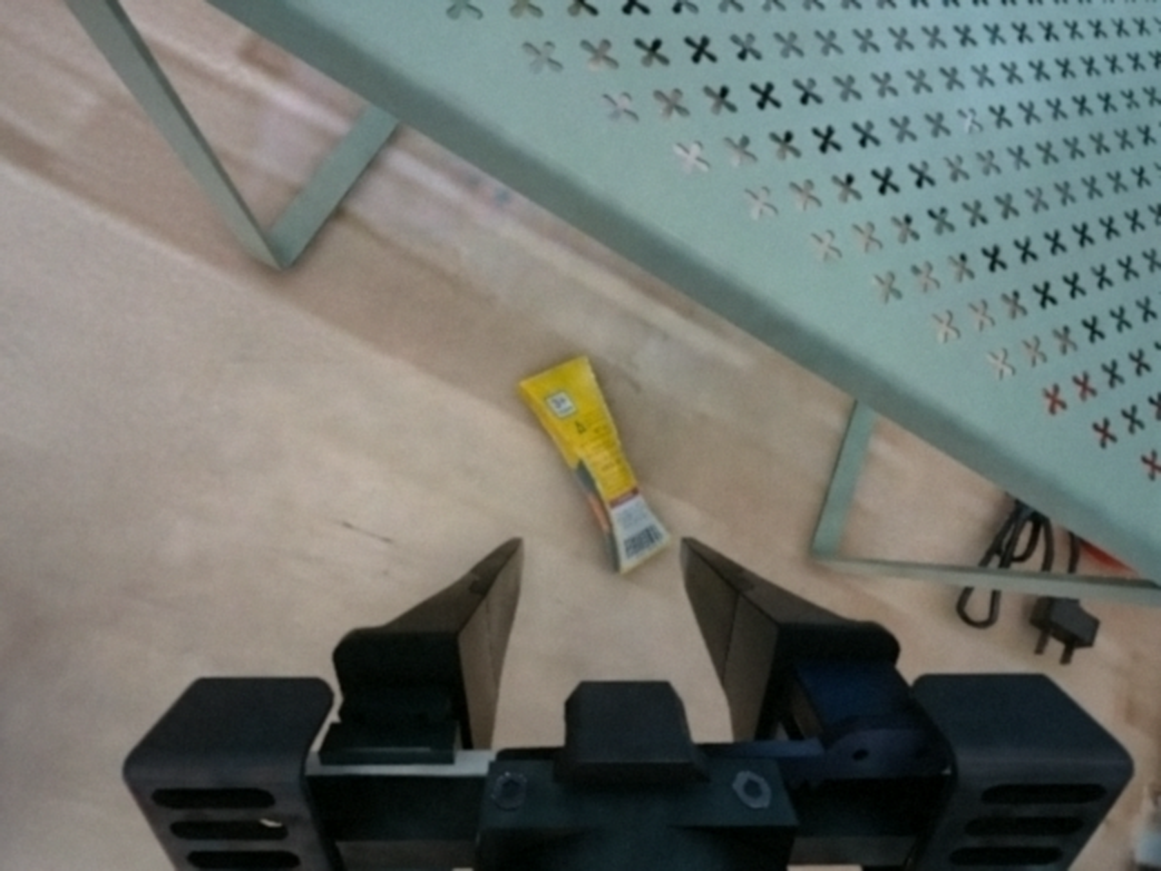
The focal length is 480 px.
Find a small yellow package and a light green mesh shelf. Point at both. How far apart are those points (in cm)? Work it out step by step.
Small yellow package: pixel (610, 490), depth ≈ 20.9 cm
Light green mesh shelf: pixel (904, 365), depth ≈ 9.6 cm
Difference across the image ≈ 6.5 cm
Depth difference = 20.9 - 9.6 = 11.3 cm
Total distance = √(difference across the image² + depth difference²) = √(6.5² + 11.3²) = 13.0 cm
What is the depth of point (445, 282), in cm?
23.1
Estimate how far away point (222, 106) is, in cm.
21.7
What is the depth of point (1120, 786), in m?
0.083
